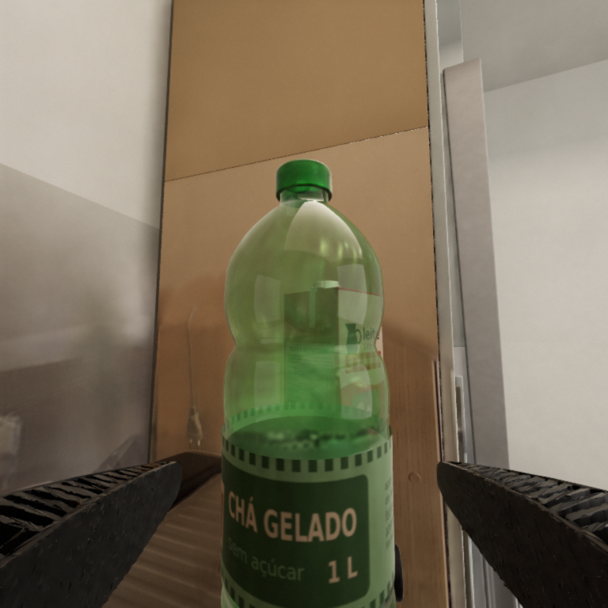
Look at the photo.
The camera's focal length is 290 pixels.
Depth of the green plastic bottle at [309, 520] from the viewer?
Somewhere near 10.5 cm.
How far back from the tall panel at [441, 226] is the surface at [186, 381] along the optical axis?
Close to 10.1 cm.
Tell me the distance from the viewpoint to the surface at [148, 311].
It's 54.6 cm away.
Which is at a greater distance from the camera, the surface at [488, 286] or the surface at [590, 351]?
That would be the surface at [590, 351].
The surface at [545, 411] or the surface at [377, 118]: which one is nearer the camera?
Going with the surface at [377, 118].
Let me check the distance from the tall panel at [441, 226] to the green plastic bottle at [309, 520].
The distance is about 34.8 cm.
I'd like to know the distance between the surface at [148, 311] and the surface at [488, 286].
It comes to 86.2 cm.
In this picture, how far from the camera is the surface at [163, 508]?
Roughly 9.6 cm.
